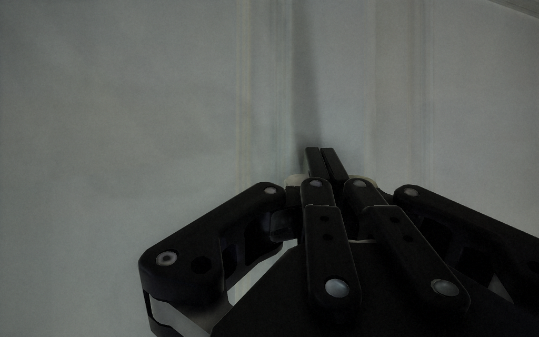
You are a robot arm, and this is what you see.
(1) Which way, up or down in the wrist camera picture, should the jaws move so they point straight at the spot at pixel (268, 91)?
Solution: Per the wrist feed, pointing the jaws at the spot at pixel (268, 91) needs a move up.
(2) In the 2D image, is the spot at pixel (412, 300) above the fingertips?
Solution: No.
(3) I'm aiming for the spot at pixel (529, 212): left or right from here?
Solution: Measured against the claw, the spot at pixel (529, 212) lies right.
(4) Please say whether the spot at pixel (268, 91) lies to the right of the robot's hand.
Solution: No.
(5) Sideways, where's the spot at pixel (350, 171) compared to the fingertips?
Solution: Lining my fingers up with the spot at pixel (350, 171) takes a sideways move of 2.1 cm right.
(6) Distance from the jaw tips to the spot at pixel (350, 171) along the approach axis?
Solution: The approach-axis offset between the TCP and the spot at pixel (350, 171) is 0.9 cm.
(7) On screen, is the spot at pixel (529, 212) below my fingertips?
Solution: Yes.
